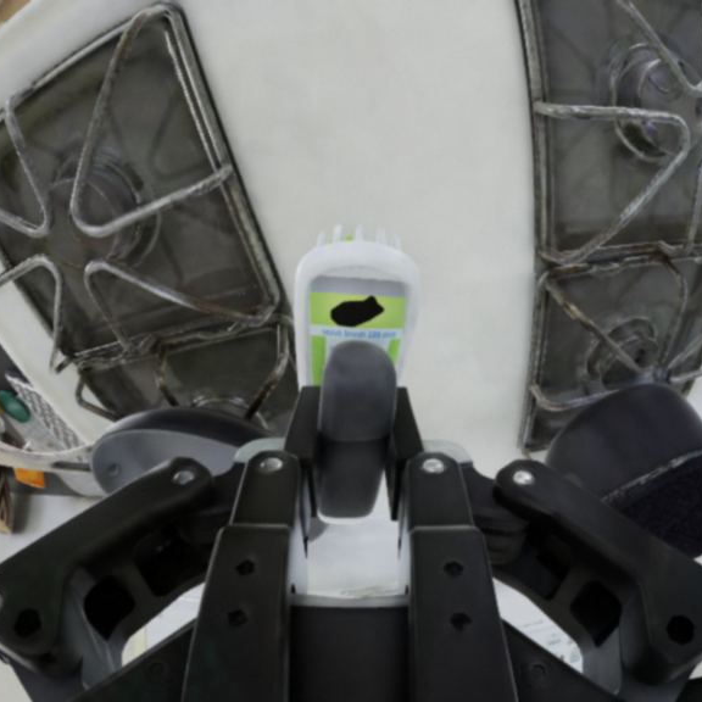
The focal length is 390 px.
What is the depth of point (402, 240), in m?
0.236
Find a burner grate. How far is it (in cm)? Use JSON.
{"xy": [677, 274], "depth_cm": 21.3}
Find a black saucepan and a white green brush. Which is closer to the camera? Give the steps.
Black saucepan: at (599, 451), depth ≈ 24.3 cm
White green brush: at (380, 311), depth ≈ 11.8 cm
Depths: 11.8 < 24.3
Closer: white green brush
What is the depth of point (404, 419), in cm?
10.0
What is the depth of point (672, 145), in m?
0.168
